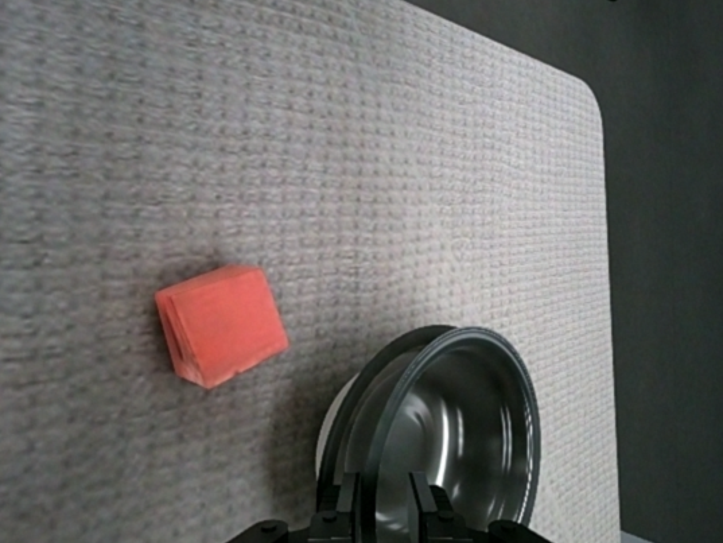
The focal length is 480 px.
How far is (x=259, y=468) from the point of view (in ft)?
0.732

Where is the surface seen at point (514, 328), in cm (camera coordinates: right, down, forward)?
(11.4, 4.2, 35.5)

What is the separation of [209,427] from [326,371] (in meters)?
0.063

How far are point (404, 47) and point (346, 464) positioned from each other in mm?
235

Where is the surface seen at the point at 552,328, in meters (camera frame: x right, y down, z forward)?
(0.156, 0.046, 0.388)

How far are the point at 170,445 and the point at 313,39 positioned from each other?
20.3 cm

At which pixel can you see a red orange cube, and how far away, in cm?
(225, 318), 17.7 cm

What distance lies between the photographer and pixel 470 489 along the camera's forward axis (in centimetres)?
26.4

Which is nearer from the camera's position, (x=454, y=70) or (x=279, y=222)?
(x=279, y=222)

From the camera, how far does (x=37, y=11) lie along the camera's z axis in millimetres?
172

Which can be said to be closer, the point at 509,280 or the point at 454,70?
the point at 454,70

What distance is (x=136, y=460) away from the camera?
190 millimetres

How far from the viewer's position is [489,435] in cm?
26.8

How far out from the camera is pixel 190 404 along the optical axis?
204 mm

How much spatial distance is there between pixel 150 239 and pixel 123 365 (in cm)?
5.0

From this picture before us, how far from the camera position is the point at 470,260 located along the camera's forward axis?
0.323 meters

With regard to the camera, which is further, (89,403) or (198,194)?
(198,194)

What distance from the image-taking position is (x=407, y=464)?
0.254 meters
